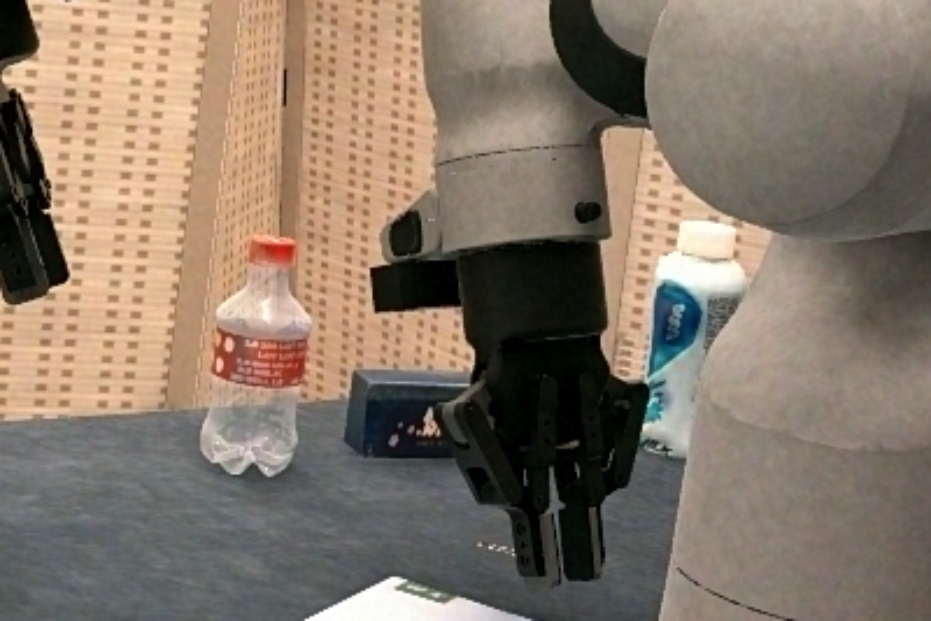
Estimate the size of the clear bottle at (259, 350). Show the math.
True size ≈ 13.1 cm
Opposite edges: (245, 469), (269, 267)
Size in pixels = sqrt((269 - 245)^2 + (469 - 267)^2) = 203 px
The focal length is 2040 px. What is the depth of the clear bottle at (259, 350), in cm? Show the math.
Depth = focal length * true size / size in pixels = 2040 * 13.1 / 203 = 131.6 cm
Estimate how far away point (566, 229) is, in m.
1.03
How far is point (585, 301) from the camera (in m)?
1.03
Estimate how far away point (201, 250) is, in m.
1.97
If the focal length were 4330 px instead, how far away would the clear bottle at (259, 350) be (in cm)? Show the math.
Depth = focal length * true size / size in pixels = 4330 * 13.1 / 203 = 279.4 cm
